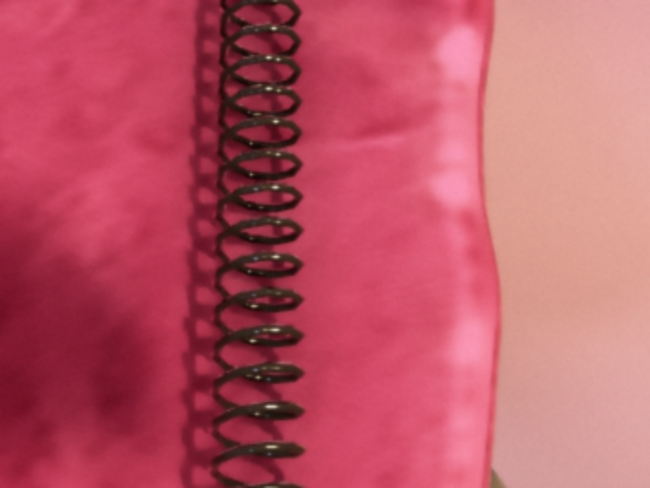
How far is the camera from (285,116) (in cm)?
21.0

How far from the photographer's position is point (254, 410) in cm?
17.7

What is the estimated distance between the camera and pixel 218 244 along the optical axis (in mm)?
193

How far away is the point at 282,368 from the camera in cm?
18.0

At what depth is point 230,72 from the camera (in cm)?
20.3

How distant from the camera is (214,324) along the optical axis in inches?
7.53

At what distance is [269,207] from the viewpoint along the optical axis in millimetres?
204
